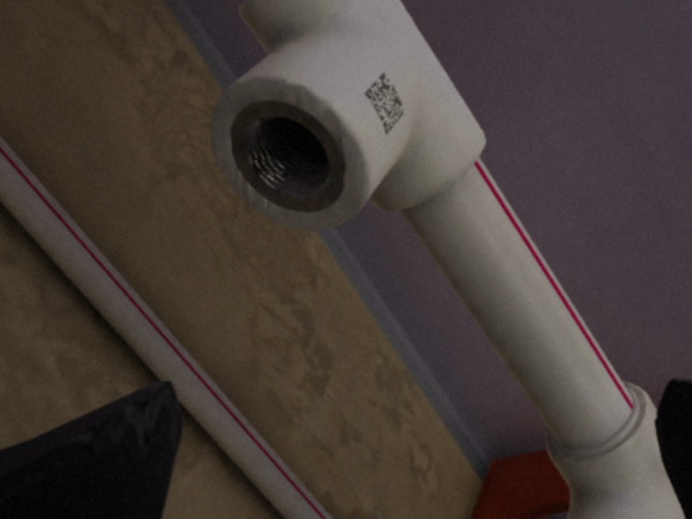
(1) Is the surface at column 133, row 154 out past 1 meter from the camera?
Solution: No.
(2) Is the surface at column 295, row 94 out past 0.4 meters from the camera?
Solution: No.
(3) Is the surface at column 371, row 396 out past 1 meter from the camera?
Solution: No.
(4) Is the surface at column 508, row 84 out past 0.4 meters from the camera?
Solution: Yes.
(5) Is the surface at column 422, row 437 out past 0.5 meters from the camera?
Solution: Yes.
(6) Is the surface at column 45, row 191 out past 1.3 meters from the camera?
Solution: No.
